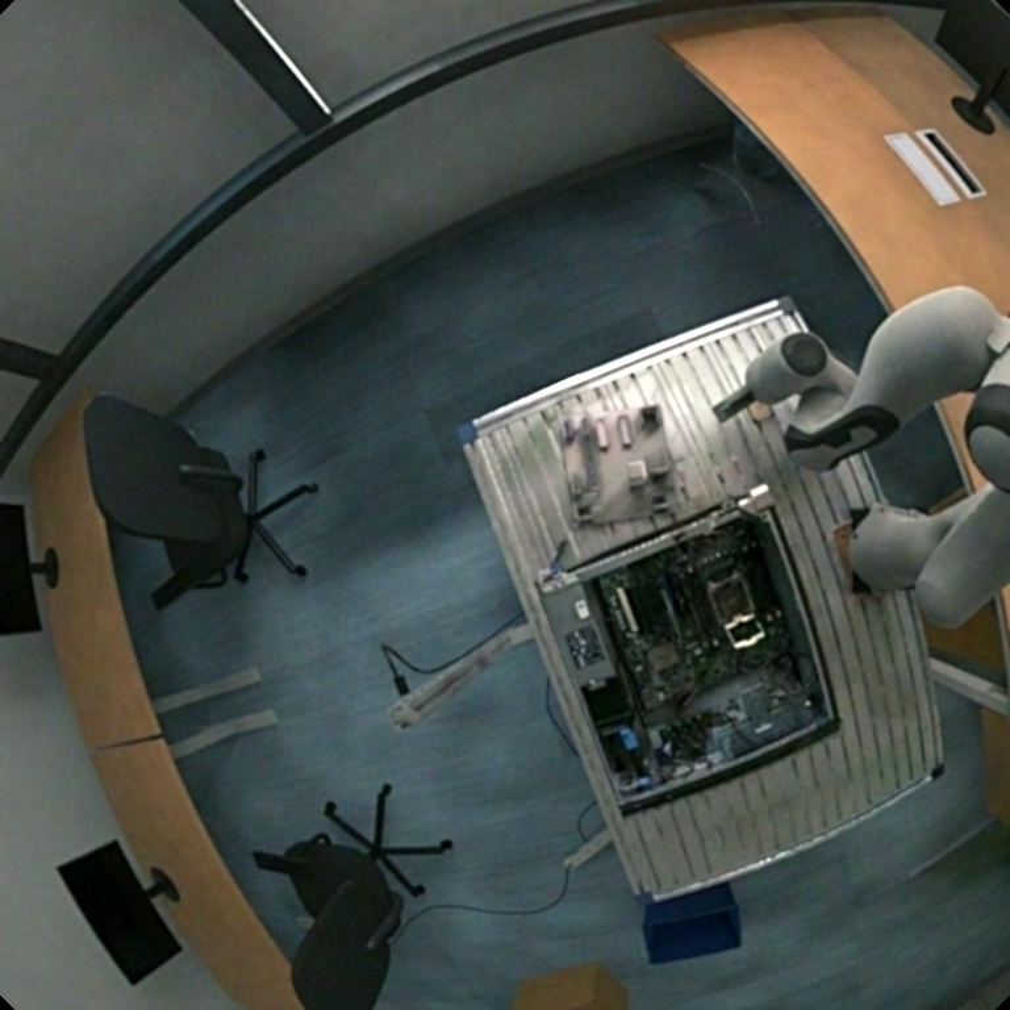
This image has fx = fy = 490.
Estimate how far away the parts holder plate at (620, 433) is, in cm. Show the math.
Physical span ≈ 21.7 cm
Edge pixels: (609, 411), (626, 519)
Span in the image = √((626 - 609)² + (519 - 411)²) = 109 px
Depth = focal length · physical span / span in the image = 490 · 21.7 / 109 = 97.6 cm
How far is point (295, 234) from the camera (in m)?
1.555
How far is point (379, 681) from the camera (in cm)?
189.8
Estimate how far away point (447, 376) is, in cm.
191.0
